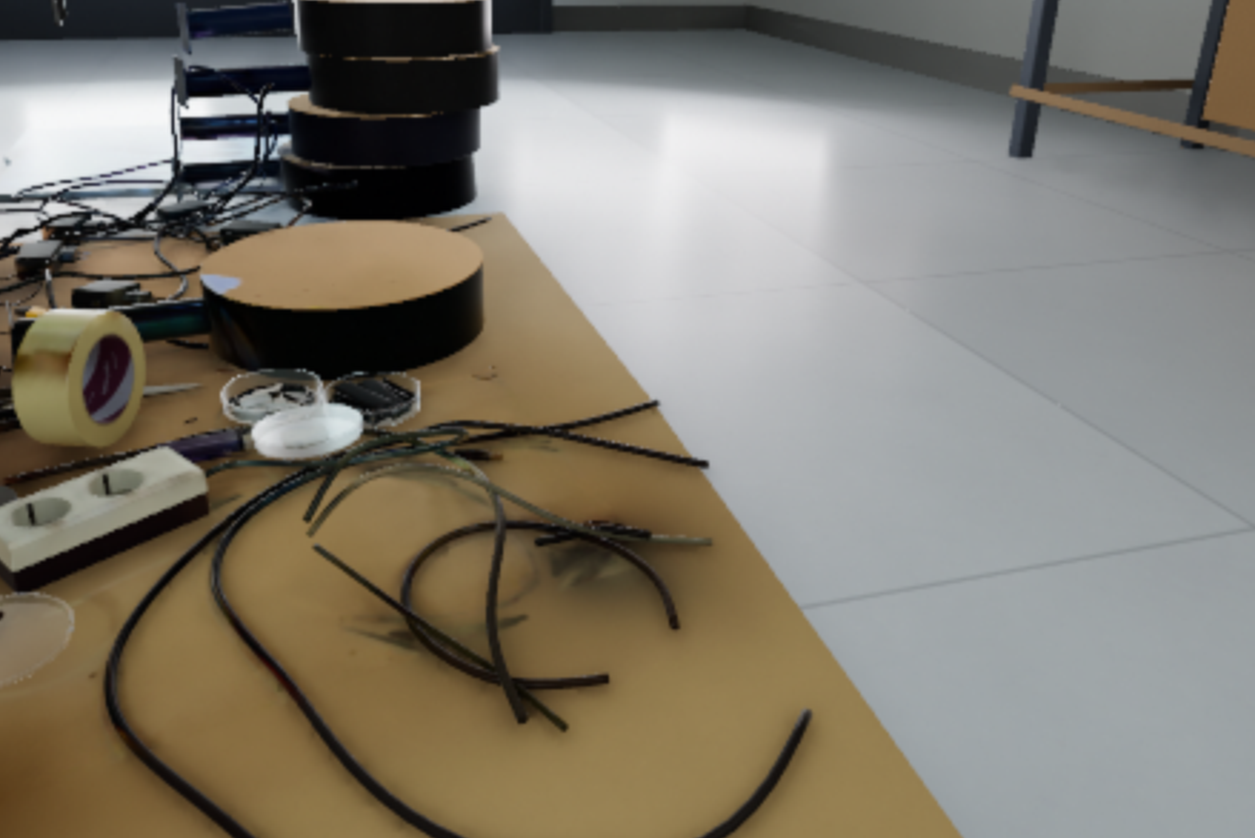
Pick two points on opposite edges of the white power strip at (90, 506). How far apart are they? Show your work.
Physical span ~ 6.6 cm
Endpoints: (80, 477), (110, 557)
Span in the image = sqrt((110 - 80)**2 + (557 - 477)**2) = 85 px
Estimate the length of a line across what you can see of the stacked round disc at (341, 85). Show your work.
Physical span ~ 37.9 cm
Endpoints: (248, 90), (500, 78)
Span in the image = sqrt((500 - 248)**2 + (90 - 78)**2) = 252 px
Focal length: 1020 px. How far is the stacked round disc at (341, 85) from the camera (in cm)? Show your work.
Distance from the camera = focal length * physical span / span in the image = 1020 * 37.9 / 252 = 153.4 cm
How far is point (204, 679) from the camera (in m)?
0.630
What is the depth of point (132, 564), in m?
0.738
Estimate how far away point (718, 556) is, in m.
0.761
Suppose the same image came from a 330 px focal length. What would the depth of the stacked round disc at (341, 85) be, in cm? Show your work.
Distance from the camera = focal length * physical span / span in the image = 330 * 37.9 / 252 = 49.6 cm
